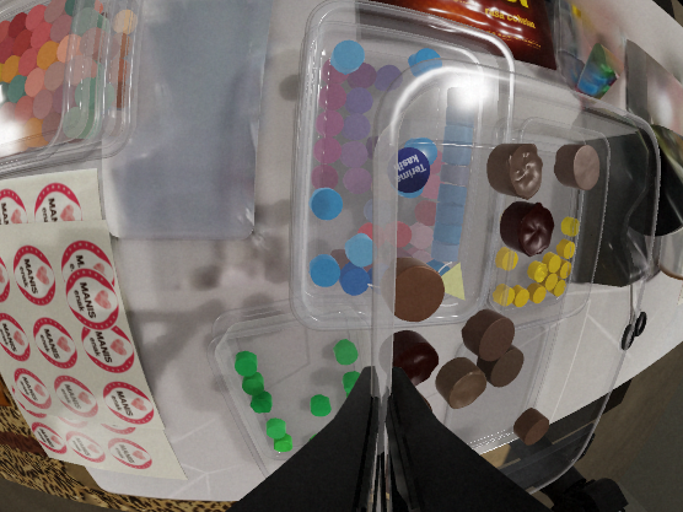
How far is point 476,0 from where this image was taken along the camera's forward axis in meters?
0.18

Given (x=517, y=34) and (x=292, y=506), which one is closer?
(x=292, y=506)

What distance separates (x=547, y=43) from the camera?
204mm

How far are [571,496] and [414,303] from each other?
489mm

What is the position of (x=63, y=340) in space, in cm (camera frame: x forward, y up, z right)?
(20.9, -7.4, -24.2)

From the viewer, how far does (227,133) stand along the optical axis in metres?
0.19

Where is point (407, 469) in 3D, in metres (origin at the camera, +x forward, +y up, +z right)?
(0.044, -0.034, 0.010)

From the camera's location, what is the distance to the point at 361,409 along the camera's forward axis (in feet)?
0.22

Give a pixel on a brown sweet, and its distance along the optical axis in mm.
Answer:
(463, 386), 108 mm

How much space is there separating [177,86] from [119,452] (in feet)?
1.17

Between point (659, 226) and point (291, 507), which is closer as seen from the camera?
point (291, 507)

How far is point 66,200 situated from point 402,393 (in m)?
0.26

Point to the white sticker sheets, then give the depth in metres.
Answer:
[154,456], 0.264 metres

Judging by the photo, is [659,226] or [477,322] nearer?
[477,322]

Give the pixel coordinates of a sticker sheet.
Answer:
(32, 329)

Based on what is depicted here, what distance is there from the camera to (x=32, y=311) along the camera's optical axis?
7.73 inches

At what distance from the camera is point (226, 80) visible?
18.3cm

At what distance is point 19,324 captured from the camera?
19.6 centimetres

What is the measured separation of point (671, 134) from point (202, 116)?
36.1 centimetres

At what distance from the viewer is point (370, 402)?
0.230 feet
